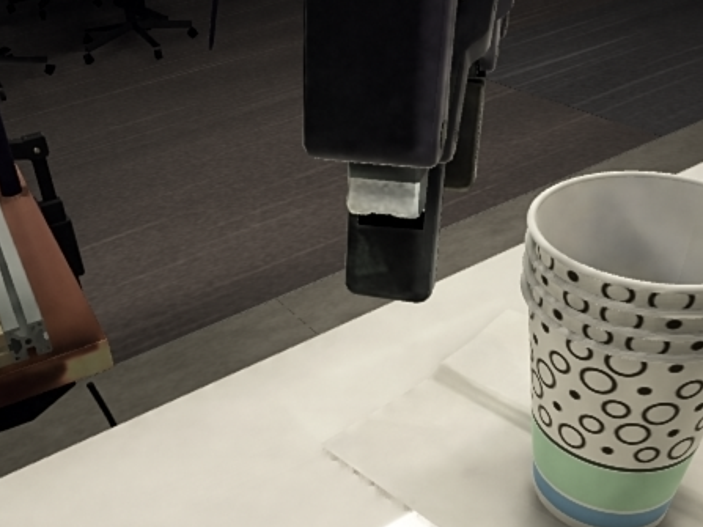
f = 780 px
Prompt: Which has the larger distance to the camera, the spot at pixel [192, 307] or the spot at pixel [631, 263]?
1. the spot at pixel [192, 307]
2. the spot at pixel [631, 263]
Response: 1. the spot at pixel [192, 307]

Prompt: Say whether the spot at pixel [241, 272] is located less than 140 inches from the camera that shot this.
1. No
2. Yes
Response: 2. Yes

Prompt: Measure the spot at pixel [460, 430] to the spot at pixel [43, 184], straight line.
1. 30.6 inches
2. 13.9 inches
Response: 1. 30.6 inches

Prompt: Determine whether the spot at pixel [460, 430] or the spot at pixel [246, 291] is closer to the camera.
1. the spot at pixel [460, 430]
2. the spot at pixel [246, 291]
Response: 1. the spot at pixel [460, 430]

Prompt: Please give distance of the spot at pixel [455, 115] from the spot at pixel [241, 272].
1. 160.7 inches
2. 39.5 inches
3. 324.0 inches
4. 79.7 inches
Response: 4. 79.7 inches

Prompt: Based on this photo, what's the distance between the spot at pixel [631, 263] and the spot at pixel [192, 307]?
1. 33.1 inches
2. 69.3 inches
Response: 2. 69.3 inches

